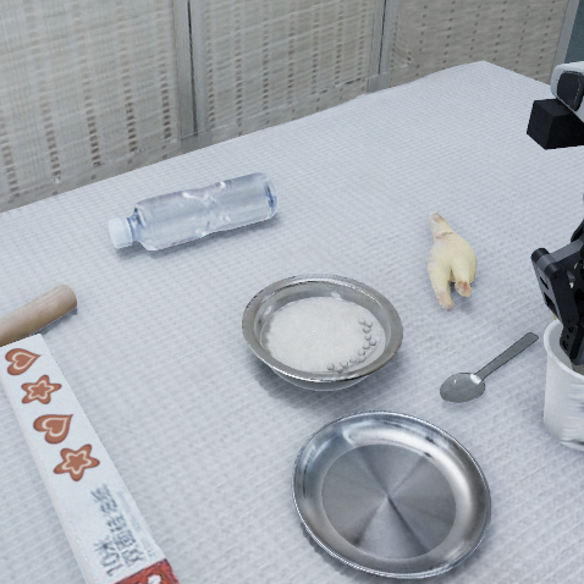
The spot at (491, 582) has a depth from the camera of 50.5 cm.
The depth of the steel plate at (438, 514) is 54.2 cm.
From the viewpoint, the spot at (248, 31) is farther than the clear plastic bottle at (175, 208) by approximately 37.1 cm.
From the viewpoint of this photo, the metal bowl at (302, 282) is 68.4 cm away.
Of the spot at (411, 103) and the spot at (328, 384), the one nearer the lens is the spot at (328, 384).
